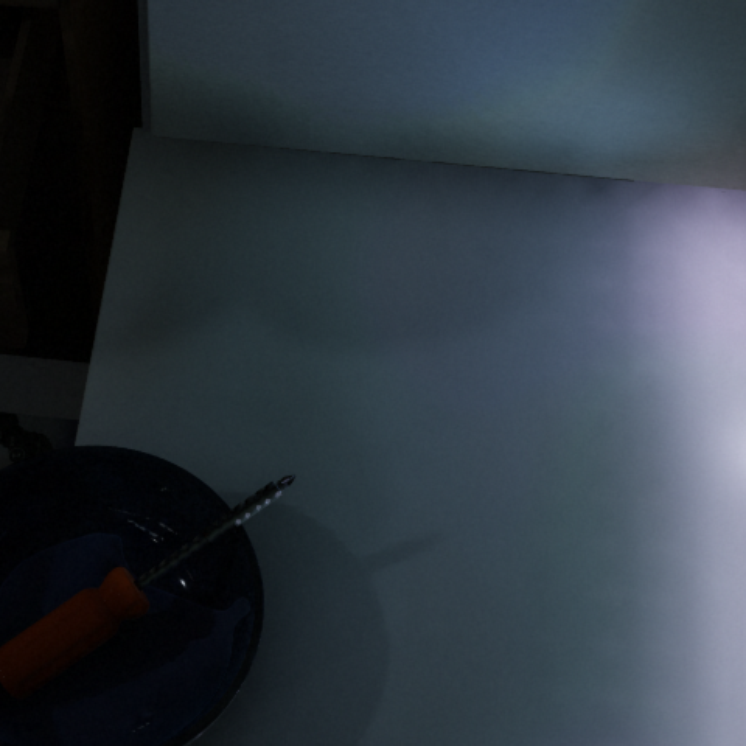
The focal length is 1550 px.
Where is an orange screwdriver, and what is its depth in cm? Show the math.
Position in the image: (25, 665)
Opposite edges: (0, 681), (295, 475)
Span in the image = sqrt((295 - 0)^2 + (681 - 475)^2) = 360 px
Real span ≈ 19.0 cm
Depth = focal length * real span / span in the image = 1550 * 19.0 / 360 = 81.8 cm
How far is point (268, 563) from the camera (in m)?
0.90
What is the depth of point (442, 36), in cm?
95.7
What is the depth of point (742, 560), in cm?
90.3
